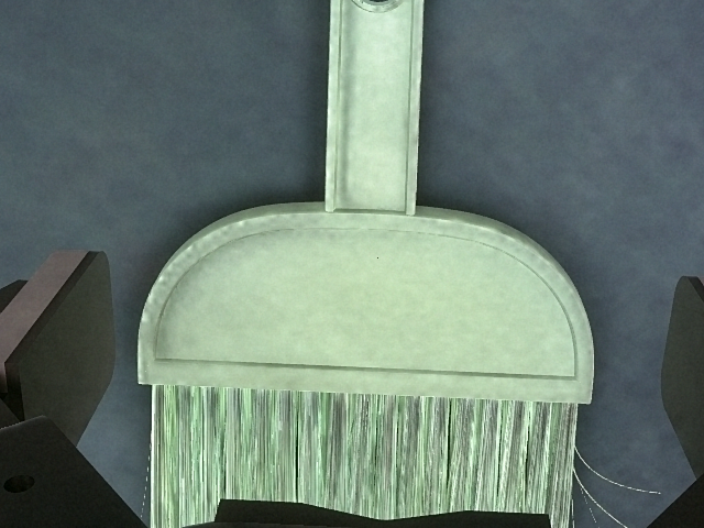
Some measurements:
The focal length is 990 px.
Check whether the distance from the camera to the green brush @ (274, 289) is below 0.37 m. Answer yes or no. yes
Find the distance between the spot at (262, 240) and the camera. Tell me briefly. Depth: 0.243 m.
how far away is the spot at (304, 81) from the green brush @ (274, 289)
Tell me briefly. It comes to 0.052 m.
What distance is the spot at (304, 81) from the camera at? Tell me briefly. Its depth is about 0.235 m.
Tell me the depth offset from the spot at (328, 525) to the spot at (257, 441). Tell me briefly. It's 0.179 m deeper.
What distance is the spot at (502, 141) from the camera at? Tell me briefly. The depth is 0.238 m.
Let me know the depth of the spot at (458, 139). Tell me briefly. Looks like 0.238 m.
